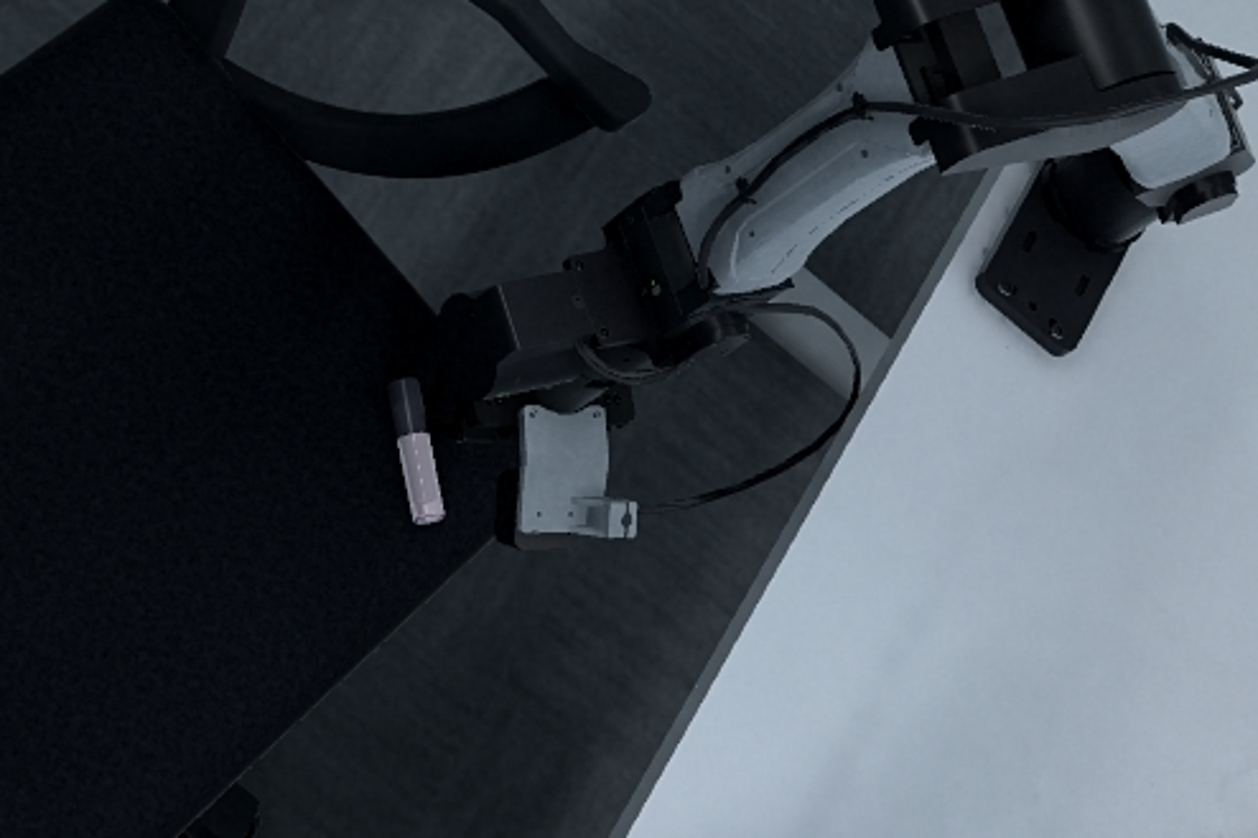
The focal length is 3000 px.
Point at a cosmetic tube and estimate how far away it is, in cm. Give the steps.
Location: (424, 505)
Edges: (412, 433), (430, 523)
Size in the image = √((430 - 412)² + (523 - 433)²) = 92 px
Physical size ≈ 5.6 cm
Distance = focal length × physical size / size in the image = 3000 × 5.6 / 92 = 182.6 cm
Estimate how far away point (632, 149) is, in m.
2.603
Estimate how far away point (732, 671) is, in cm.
152.2
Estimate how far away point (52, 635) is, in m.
1.685
